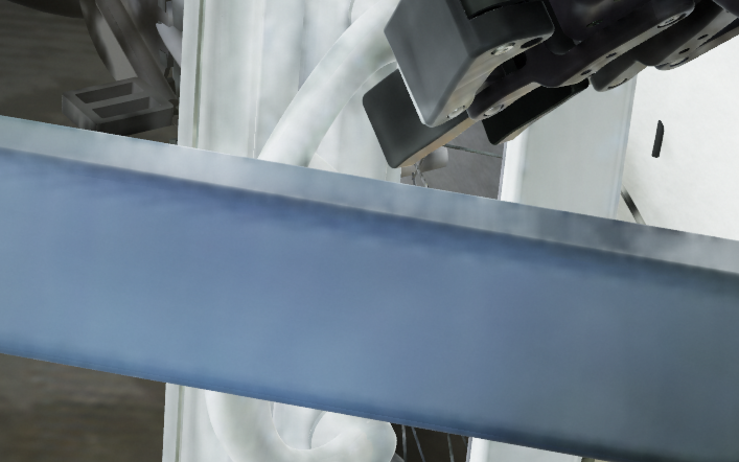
The distance from the camera to the spot at 710,104 comes out to 249.7 centimetres.
From where the picture was taken, the spot at 530,348 is about 41.0 centimetres away.
The camera sees the spot at 697,73 at a depth of 250.1 centimetres.
The spot at 612,122 appears at a camera distance of 106.0 centimetres.
Measured in 3D, the distance from the spot at 612,122 to the spot at 589,227 is 63.8 centimetres.
The depth of the spot at 447,192 is 43.7 centimetres.
Measured from the camera, the spot at 272,100 is 81.7 centimetres away.
